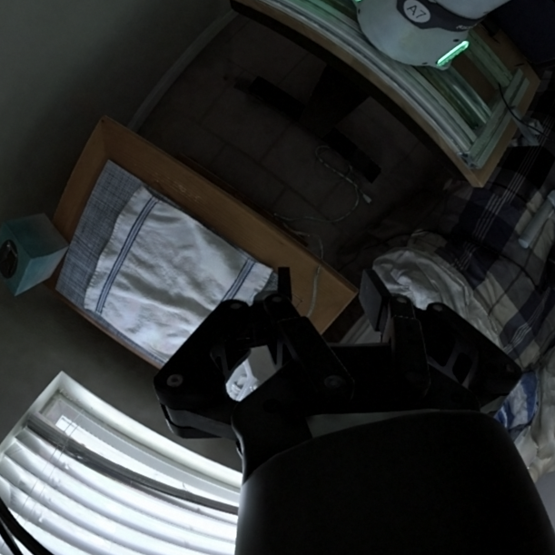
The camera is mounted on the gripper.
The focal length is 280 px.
Estimate how far from the lens the tissue box at [34, 235] is. Answer in inches.

Looks like 16 inches.

Estimate how far from the lens the grey tube at [553, 199] is. Answer in inches.

Looks like 18 inches.

Estimate how far from the lens the point at [260, 186] is. Answer in inches.

Looks like 43 inches.

Estimate how far from the lens the grey woven placemat at [84, 263] is. Answer in inches.

Looks like 20 inches.

Estimate how far from the lens the point at [241, 144] is. Answer in inches.

Looks like 41 inches.

Estimate how far from the lens the point at [6, 357] is. Answer in inches.

Looks like 15 inches.

Please report the distance between the lens and the point at [314, 101]. Answer in inches.

Roughly 25 inches.

Taking depth into account, what's the distance between the grey tube at [553, 199] and the grey woven placemat at [84, 263]? Answer in inches.

46 inches or so.

